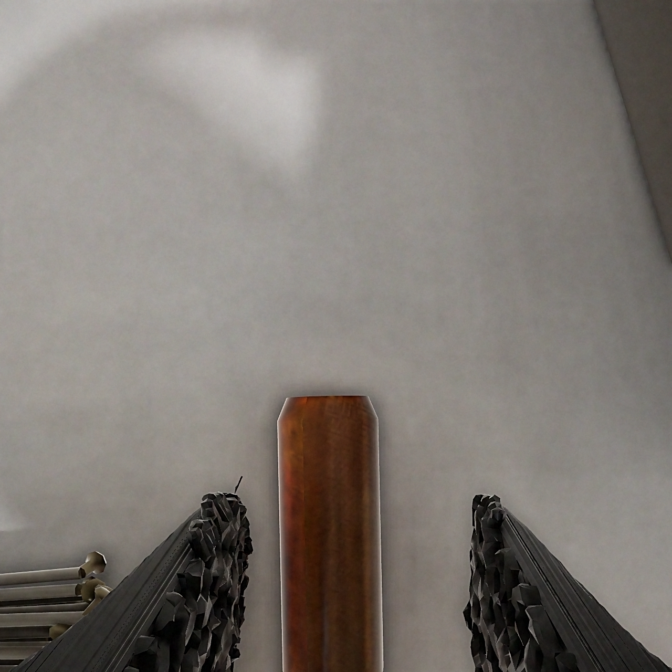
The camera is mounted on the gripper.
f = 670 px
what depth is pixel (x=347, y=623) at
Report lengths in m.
0.106 m
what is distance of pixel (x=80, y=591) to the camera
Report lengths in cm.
11.1 cm
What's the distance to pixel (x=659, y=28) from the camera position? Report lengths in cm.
11.4 cm
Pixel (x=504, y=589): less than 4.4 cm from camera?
no
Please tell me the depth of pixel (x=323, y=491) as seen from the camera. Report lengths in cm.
10.8 cm
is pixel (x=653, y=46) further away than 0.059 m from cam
yes
